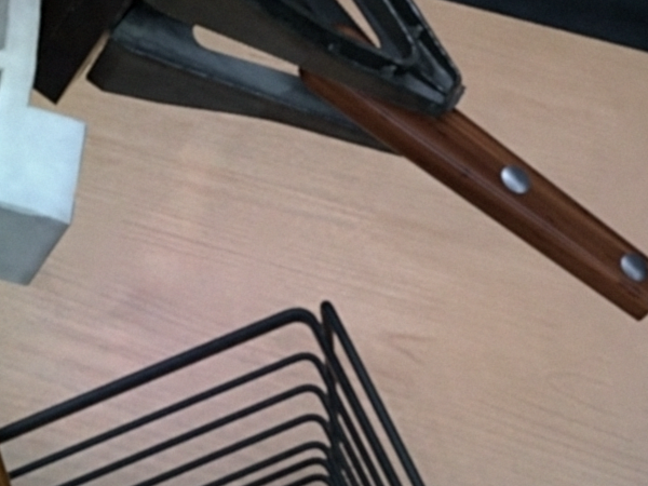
What is the range offset of the surface at (478, 242) behind the surface at (336, 408)?
A: 35 cm
B: 15 cm
C: 23 cm
B
Which is closer to the camera if you compare the surface at (211, 90) and the surface at (544, 305)?
A: the surface at (211, 90)
B: the surface at (544, 305)
A
Say whether the surface at (401, 167) sits closer to the lens than the surface at (315, 31) does.
A: No
B: Yes
A
The surface at (68, 294) — depth?
A: 89 cm
B: 150 cm
A
Not the pixel distance, the real one: how far is the surface at (544, 305) from the surface at (315, 31)?
A: 25 cm
B: 14 cm
A
How far from the surface at (336, 408) is the surface at (211, 90)?
A: 6 cm
B: 11 cm
C: 8 cm
D: 4 cm
B
